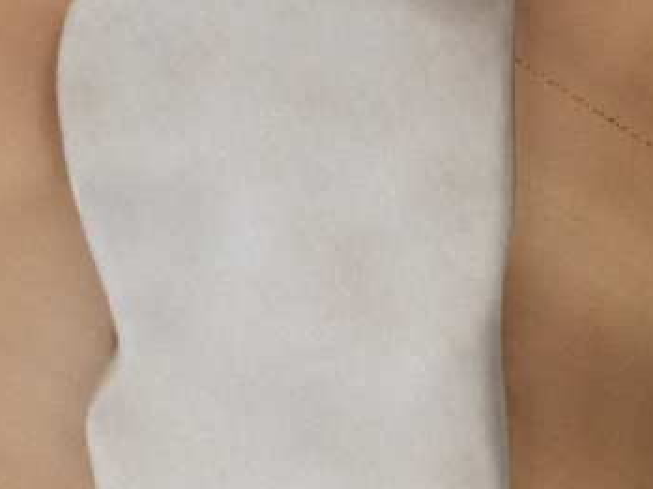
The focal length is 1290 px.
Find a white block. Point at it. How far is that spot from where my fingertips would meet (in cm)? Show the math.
Where the fingertips would meet: pixel (307, 383), depth ~ 15.1 cm
White block: pixel (204, 150), depth ~ 18.6 cm
Ahead = object depth - fingertip depth = 18.6 - 15.1 = 3.5 cm
Right of the fingertips ~ -1.5 cm
Down from the fingertips ~ -2.9 cm
Straight-line distance = sqrt(ahead**2 + right**2 + down**2) = sqrt(3.5**2 + (-1.5)**2 + (-2.9)**2) = 4.8 cm
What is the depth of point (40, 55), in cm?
20.7
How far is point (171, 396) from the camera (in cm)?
19.7
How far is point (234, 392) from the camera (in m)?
0.197
